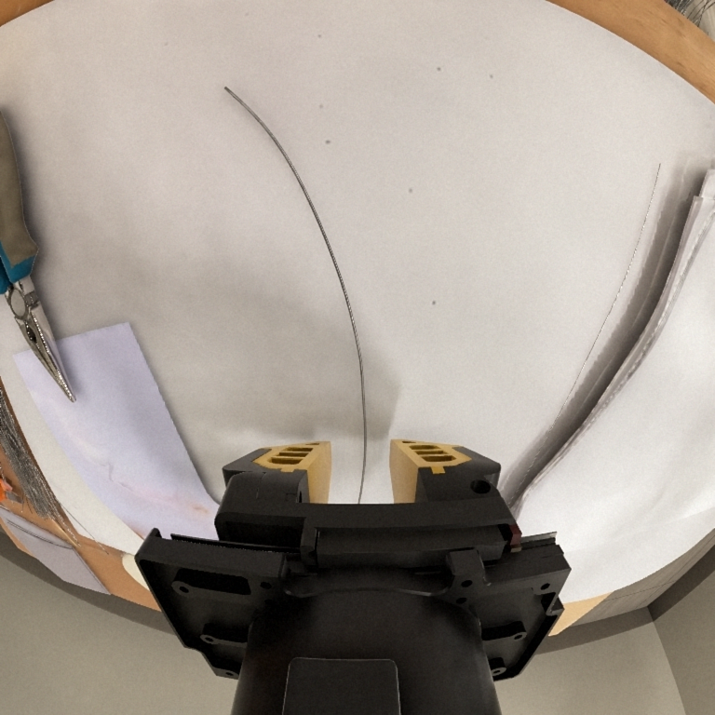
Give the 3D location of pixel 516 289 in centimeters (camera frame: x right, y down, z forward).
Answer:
(6.4, -2.8, 13.7)

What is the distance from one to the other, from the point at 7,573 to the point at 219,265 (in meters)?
1.786

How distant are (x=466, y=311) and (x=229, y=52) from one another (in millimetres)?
137

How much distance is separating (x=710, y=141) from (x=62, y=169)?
300 mm

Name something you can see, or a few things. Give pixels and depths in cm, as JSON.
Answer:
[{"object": "pale grey sheet", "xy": [31, 532], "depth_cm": 27.7}]

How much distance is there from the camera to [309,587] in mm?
64

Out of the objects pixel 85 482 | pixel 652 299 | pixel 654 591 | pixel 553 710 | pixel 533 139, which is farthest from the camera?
pixel 654 591

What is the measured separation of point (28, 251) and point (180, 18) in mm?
121

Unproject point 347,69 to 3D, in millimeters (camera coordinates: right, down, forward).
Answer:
(-3, -99, 100)

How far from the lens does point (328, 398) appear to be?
16.4 centimetres

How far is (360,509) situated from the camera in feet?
0.259

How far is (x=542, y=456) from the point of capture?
18.1 centimetres

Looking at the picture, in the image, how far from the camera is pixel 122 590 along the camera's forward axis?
320 millimetres

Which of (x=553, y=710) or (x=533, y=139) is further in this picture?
(x=553, y=710)

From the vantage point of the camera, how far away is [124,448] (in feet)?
0.601

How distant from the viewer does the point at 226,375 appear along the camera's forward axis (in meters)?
0.159

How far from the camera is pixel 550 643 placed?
1028mm

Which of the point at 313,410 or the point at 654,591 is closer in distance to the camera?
the point at 313,410
